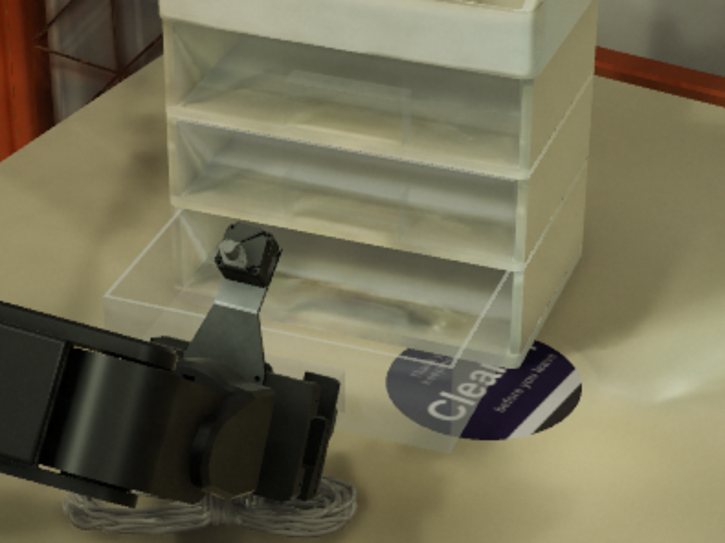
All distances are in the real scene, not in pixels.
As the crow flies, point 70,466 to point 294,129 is 14.3 in.
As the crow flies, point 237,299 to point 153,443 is 6.2 in.
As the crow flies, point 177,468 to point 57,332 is 3.6 in.
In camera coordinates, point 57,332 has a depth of 42.2 in.
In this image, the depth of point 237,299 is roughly 47.9 in.
